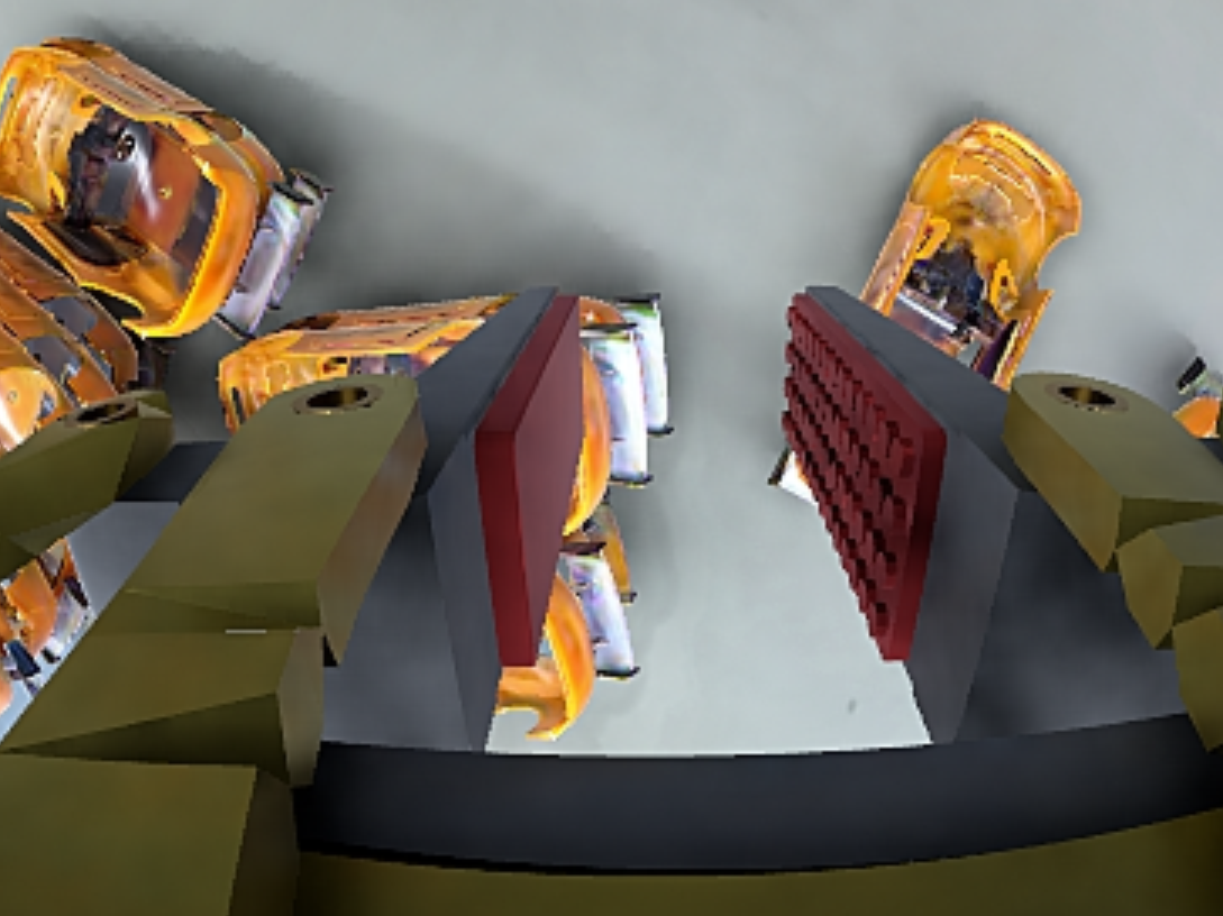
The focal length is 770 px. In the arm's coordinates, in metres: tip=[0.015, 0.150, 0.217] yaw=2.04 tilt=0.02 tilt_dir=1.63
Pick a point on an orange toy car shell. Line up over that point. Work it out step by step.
Orange toy car shell: pixel (55, 139)
Where the gripper would land: (658, 246)
Gap right in the image ≈ -0.196 m
Gap up in the image ≈ 0.059 m
Image right, in the arm's axes = (cos(yaw), sin(yaw)) = (cos(2.04), sin(2.04)) = (-0.452, 0.892)
Image up, in the arm's axes = (-sin(yaw), cos(yaw)) = (-0.892, -0.452)
Move = gap right × image right + gap up × image up = -0.196 × (-0.452, 0.892) + 0.059 × (-0.892, -0.452) = (0.036, -0.202) m
Target = tip + move = (0.015, 0.150) + (0.036, -0.202) = (0.051, -0.052) m
Distance to move = √(0.036² + (-0.202)²) = 0.205 m
Lined up already (within 0.02 m)? 0.205 ≥ 0.02, so no
